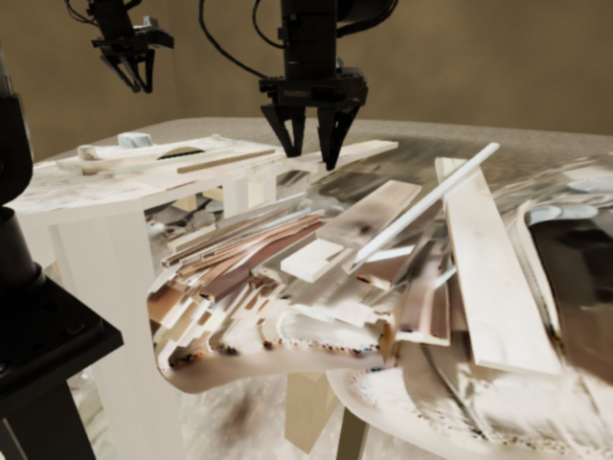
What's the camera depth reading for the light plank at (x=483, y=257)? 31.7 cm.
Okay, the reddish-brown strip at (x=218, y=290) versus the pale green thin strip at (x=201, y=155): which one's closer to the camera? The closer one is the reddish-brown strip.
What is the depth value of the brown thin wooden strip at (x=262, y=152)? Roughly 79.4 cm from the viewpoint.
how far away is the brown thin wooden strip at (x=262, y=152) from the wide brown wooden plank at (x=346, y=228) About 48.7 cm apart.
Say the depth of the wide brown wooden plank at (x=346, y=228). It's roughly 38.2 cm from the lens.
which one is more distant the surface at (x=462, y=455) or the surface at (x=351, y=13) The surface at (x=351, y=13) is more distant.
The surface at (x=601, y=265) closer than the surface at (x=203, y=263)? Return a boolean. True
